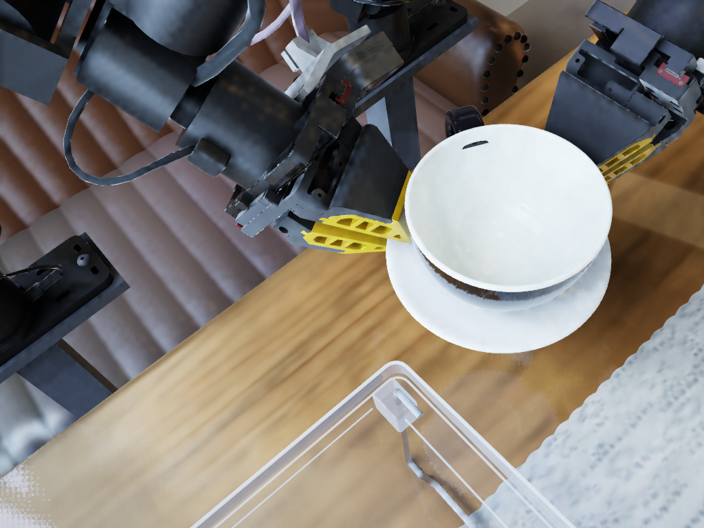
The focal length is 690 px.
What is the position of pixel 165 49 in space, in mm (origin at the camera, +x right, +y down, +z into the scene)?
(-92, -105, 338)

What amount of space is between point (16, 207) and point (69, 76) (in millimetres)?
235

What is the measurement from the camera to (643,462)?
47.6 centimetres

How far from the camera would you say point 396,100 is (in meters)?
0.768

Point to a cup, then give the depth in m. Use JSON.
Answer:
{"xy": [513, 205], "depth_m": 0.409}

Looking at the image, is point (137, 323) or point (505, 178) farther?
point (137, 323)

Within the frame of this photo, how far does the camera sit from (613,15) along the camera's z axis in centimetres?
35.8

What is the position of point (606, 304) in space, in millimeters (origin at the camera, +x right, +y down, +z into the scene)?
(202, 32, 545)

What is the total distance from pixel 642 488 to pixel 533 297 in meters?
0.217

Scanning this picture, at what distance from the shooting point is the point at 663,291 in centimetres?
54.4

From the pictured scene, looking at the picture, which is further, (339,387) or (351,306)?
(351,306)

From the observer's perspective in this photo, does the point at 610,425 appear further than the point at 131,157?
No

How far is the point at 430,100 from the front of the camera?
1179mm

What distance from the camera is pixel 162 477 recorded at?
52.4cm

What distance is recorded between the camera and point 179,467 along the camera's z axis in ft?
1.727

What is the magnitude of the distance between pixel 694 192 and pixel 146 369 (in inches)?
19.28

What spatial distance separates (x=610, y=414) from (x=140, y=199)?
0.862 m

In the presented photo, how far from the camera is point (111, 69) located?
335 mm
